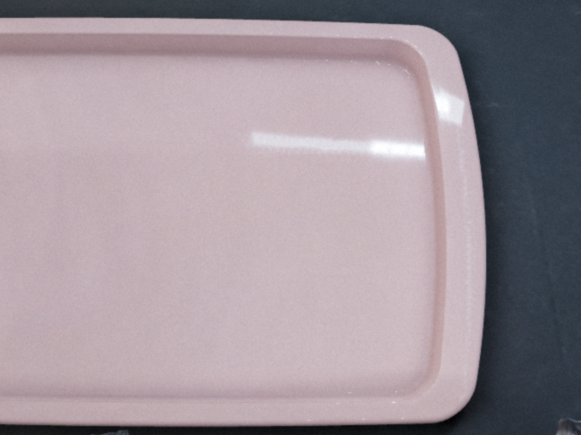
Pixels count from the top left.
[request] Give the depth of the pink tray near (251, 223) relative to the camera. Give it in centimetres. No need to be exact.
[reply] Approx. 32 centimetres.
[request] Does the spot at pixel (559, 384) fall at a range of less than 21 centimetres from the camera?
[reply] No.
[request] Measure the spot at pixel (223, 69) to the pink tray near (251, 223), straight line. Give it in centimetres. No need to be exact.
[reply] Approx. 6 centimetres.
